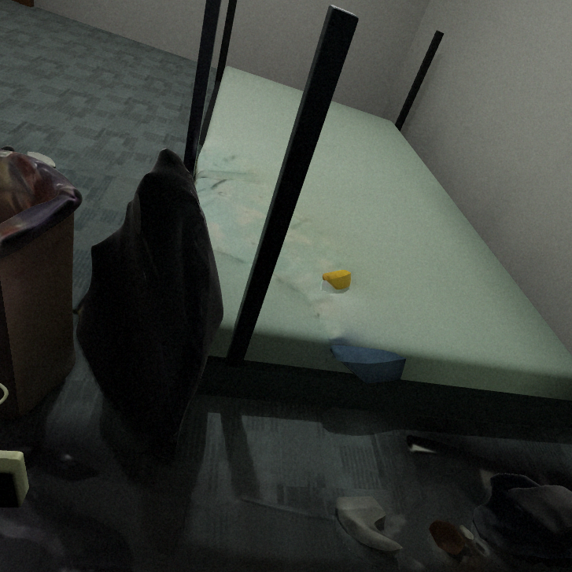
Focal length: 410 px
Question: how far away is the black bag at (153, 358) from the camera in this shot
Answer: About 0.652 m from the camera.

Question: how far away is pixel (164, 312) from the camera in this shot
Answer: About 0.595 m from the camera.

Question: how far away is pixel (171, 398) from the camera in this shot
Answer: About 0.601 m from the camera.

